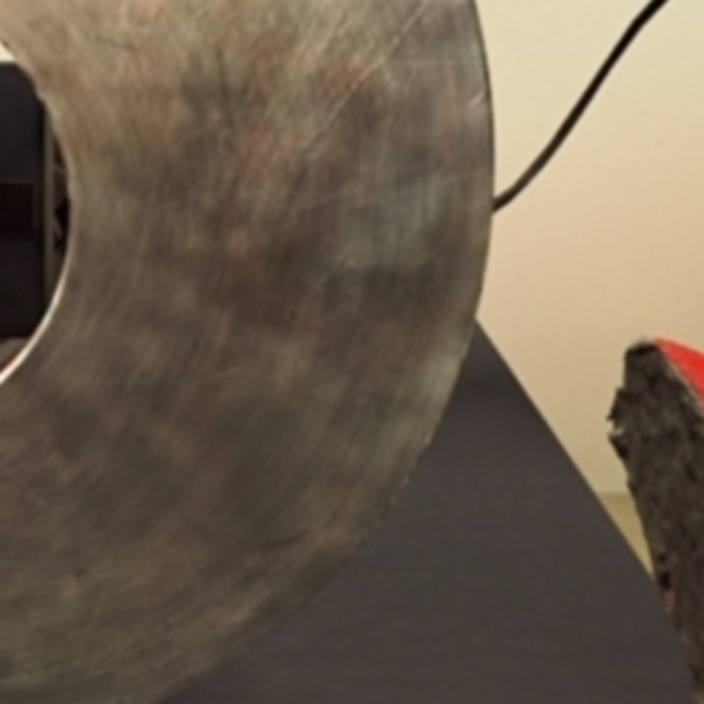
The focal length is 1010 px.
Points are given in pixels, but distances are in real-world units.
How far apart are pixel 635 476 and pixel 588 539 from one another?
459 millimetres

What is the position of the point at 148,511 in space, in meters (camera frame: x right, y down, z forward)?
(-0.023, 0.018, 0.113)

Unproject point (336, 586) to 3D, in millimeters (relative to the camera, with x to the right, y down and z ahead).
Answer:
(-8, 106, 477)

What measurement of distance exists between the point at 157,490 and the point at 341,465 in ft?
0.067

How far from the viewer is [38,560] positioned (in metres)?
0.114

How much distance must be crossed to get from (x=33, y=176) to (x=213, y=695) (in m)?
0.278

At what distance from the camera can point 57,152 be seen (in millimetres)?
342

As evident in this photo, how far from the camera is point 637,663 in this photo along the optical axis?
0.438 m

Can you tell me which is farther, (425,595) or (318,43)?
(425,595)

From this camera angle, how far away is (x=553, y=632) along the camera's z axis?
45.4 cm

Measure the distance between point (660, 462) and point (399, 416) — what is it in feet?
0.117

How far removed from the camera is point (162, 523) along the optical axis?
0.114 m

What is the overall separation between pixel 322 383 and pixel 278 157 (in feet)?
0.082

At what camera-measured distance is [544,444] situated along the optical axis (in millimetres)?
629

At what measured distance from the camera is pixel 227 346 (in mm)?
107

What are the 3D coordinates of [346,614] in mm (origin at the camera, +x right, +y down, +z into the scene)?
(-4, 113, 457)

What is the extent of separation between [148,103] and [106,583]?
55 millimetres

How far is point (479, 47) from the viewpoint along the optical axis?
0.098m

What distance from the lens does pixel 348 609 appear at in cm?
46.0
